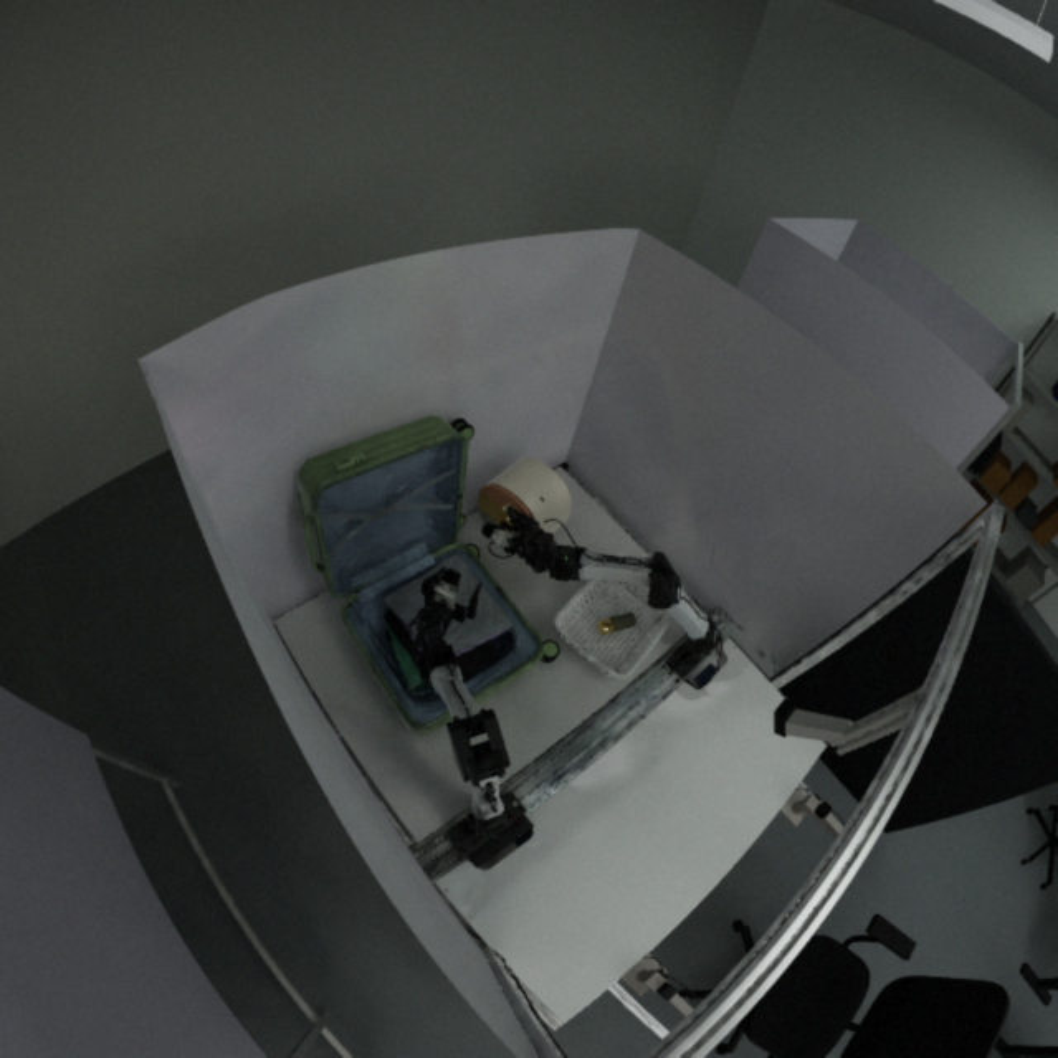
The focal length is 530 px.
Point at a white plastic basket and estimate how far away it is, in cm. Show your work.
Position in the image: (625, 592)
Edge pixels: (578, 592), (650, 651)
Apparent span = √((650 − 578)² + (651 − 592)²) = 93 px
True span ≈ 26.6 cm
Depth = focal length × true span ÷ apparent span = 530 × 26.6 ÷ 93 = 151.6 cm
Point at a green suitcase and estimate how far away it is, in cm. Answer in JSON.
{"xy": [402, 529], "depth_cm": 149.2}
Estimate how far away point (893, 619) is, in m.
1.572
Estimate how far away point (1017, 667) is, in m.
1.185
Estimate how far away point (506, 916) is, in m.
1.030
